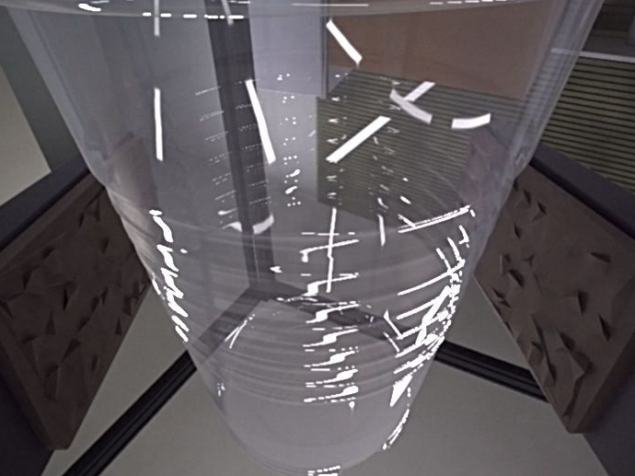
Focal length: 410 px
is the surface at (86,365) closer than 3 cm to the camera
Answer yes or no.
=> no
Tell me how far into the scene the surface at (104,436) sits, measured from the camera. Report lengths in centimeters. Round it.
=> approximately 115 cm
Report the depth value at the surface at (13,353). Report lengths in centimeters. Round it.
=> approximately 4 cm
How far is the surface at (44,370) from where the picture was taken, in centimeters? Round it.
=> approximately 4 cm
